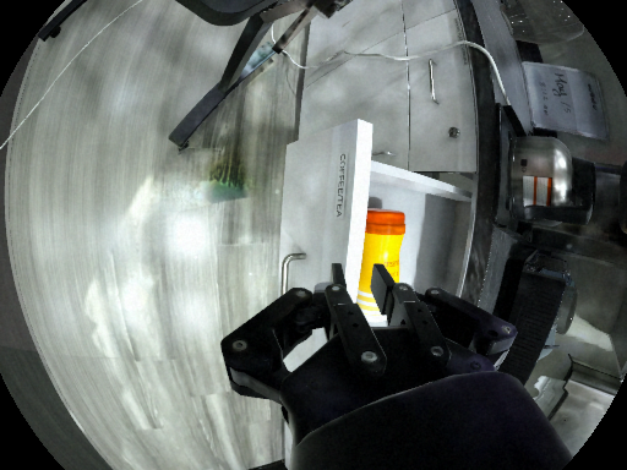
- depth order the steel coffee carafe near (x=546, y=193) vs the black ribbed box near (x=500, y=310) - farther: The black ribbed box
- the point at (x=399, y=356)–the black ribbed box near (x=500, y=310) distance: 52.4 cm
- more remote of the point at (x=174, y=376) and the point at (x=552, y=231): The point at (x=174, y=376)
- sensor-to-point at (x=399, y=356) distance: 7.6 cm
